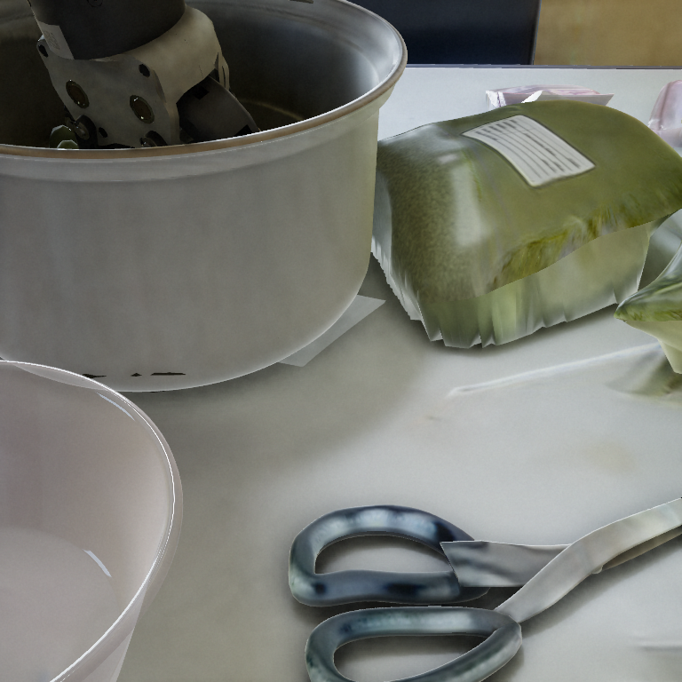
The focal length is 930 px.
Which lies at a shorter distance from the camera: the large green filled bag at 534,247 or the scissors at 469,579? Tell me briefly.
The scissors, I think.
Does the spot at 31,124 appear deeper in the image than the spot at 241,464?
yes
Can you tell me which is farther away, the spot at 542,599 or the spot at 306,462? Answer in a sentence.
I think the spot at 306,462.
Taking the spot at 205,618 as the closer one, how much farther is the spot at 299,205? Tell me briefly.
Just about 5.5 cm.
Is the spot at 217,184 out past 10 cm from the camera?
yes
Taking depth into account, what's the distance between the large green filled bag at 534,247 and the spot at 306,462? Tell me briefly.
roughly 15.3 cm
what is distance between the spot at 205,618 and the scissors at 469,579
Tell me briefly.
About 9.2 cm, straight-line.
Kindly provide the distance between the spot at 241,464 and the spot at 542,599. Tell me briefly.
roughly 13.5 cm
